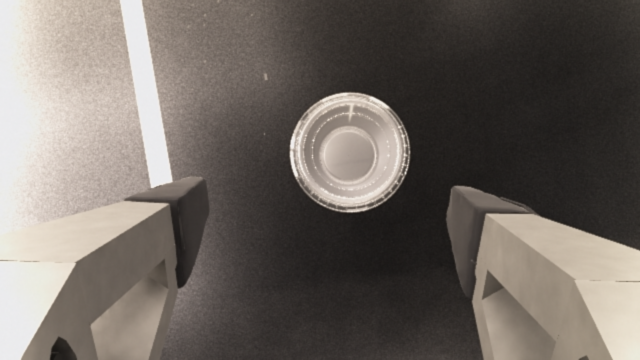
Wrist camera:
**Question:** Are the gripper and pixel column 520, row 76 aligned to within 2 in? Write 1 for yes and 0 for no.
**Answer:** 0

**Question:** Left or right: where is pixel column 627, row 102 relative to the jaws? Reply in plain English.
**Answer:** Pixel column 627, row 102? right.

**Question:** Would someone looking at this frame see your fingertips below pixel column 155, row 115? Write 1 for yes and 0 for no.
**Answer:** 1.

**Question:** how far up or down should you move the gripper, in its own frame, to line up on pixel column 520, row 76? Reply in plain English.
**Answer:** The up/down move of the end effector in its own frame that lines it up with pixel column 520, row 76 is 0.5 in down.

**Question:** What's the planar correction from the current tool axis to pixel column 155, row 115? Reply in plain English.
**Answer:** Go 3.2 in to the left and 1.2 in down.

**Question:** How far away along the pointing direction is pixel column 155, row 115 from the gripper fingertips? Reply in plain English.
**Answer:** Something like 4.5 in.

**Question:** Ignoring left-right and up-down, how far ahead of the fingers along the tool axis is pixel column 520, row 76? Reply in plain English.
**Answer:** That'd be 4.9 in.

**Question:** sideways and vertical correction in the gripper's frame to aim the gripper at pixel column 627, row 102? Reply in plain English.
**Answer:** The sideways and vertical offset from the gripper's axis to pixel column 627, row 102 is 5.3 in to the right and 0.9 in down.

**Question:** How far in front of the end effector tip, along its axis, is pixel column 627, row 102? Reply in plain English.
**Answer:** About 4.7 in.

